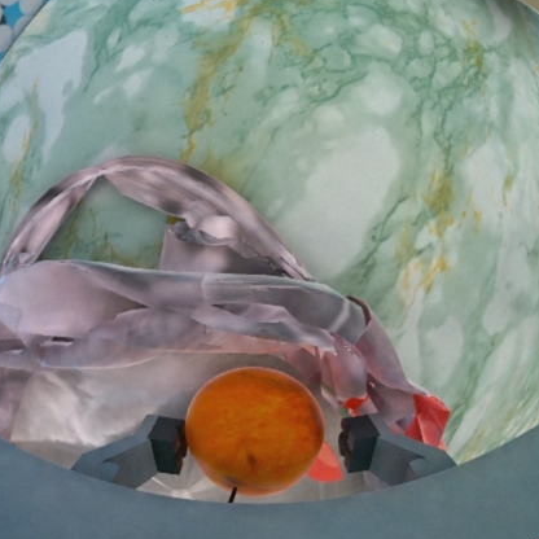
How far are you from point (x=187, y=68)? Measure from the fingertips. Use cm.
16.5
Please say distance from gripper finger tip until point (x=301, y=68). Use cm.
16.2
alignment move for point (x=305, y=49), in cm?
right by 2.2, up by 17.0
